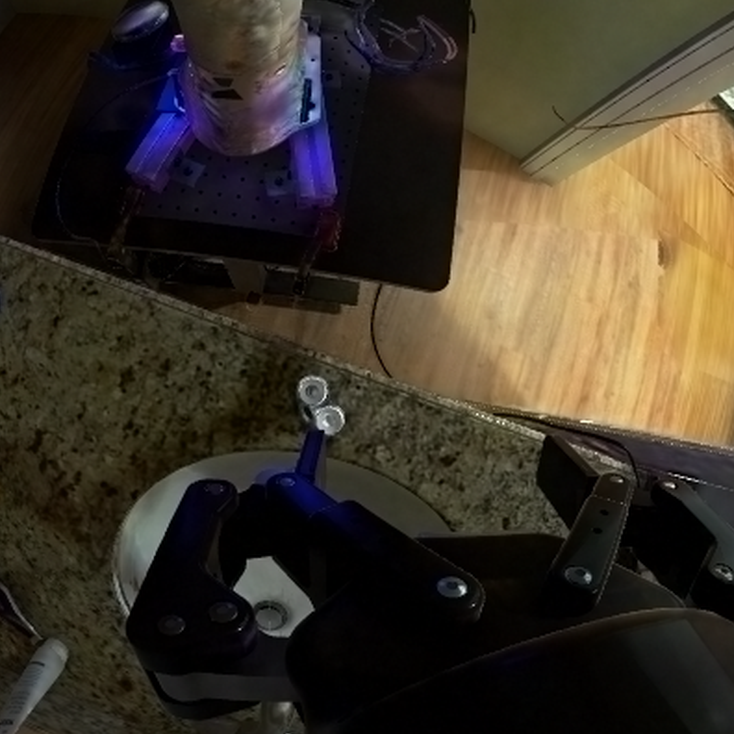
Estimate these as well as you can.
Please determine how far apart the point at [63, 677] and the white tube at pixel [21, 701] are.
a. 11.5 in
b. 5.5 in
b.
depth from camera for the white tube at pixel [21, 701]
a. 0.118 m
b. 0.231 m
b.
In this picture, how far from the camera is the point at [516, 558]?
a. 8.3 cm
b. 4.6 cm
a.
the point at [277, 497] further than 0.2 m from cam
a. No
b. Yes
a.
